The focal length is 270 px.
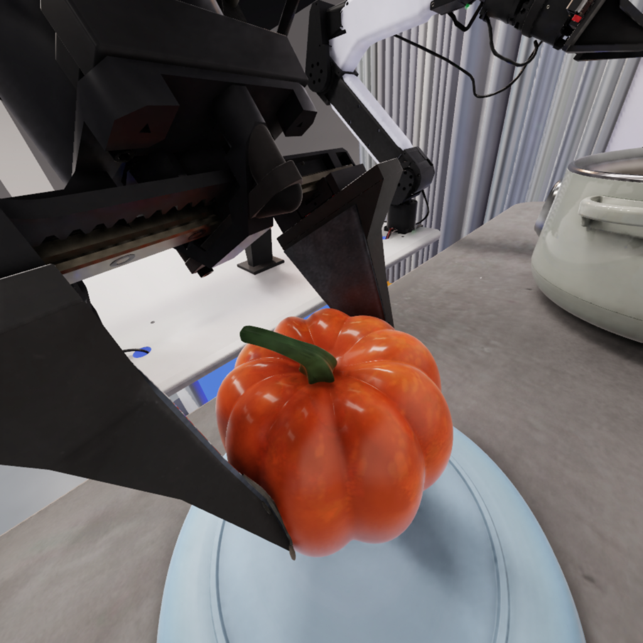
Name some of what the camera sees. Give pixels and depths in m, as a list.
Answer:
- orange pumpkin (363, 400): 0.071 m

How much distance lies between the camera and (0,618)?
139mm

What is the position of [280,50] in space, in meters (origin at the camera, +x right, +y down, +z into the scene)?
(-0.010, -0.068, 0.068)

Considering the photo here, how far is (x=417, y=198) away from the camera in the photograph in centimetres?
154.0

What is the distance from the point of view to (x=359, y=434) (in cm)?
6.5

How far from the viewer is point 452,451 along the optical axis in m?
0.155

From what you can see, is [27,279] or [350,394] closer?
[27,279]

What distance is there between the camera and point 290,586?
115 millimetres

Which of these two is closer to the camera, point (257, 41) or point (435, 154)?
point (257, 41)

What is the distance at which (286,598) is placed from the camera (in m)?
0.113

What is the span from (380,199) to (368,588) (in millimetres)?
155

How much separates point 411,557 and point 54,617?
7.10 inches

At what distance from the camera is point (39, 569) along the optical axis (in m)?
0.155

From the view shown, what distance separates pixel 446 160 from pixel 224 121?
5.456 ft

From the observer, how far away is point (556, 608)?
0.104m

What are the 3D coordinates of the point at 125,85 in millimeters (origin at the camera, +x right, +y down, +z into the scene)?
(-30, -35, 41)

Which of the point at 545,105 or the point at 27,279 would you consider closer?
the point at 27,279
